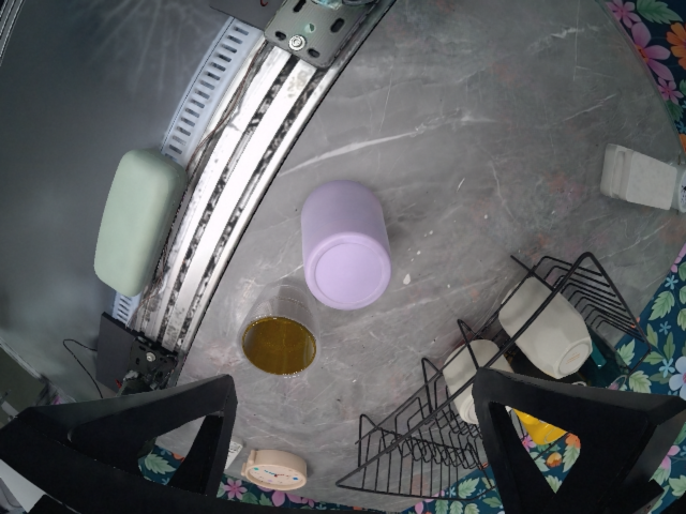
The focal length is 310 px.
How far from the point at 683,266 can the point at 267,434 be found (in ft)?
3.04

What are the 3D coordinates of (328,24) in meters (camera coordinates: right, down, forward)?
(-0.013, -0.212, 0.226)

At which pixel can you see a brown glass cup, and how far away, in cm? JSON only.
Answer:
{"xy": [272, 347], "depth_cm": 32.8}

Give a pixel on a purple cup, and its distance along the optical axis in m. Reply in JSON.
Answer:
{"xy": [337, 217], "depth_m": 0.221}

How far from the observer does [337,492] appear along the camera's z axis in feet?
1.96

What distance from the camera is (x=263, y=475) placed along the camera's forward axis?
50.5 centimetres

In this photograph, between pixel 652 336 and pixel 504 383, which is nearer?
pixel 504 383

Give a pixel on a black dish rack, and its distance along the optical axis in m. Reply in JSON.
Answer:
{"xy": [431, 412], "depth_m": 0.301}

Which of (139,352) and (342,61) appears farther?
(139,352)

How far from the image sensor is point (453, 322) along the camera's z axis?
392mm

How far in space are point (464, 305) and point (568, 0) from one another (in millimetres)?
440

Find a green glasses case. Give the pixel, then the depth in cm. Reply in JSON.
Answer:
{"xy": [133, 231], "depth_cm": 26.5}

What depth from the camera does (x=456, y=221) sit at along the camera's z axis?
33.4 cm

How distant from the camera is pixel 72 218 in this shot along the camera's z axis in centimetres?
30.2

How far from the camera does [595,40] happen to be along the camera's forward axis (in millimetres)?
236

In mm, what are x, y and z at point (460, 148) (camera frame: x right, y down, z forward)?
(126, -116, 301)

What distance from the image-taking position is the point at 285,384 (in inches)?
16.82

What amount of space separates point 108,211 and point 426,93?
13.78 inches

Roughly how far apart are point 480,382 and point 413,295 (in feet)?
0.89

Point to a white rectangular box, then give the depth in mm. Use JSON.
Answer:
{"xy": [641, 170], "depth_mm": 255}

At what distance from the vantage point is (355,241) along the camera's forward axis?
201 millimetres

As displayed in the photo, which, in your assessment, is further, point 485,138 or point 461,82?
point 485,138

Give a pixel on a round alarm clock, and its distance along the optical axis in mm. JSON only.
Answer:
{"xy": [283, 465], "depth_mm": 472}
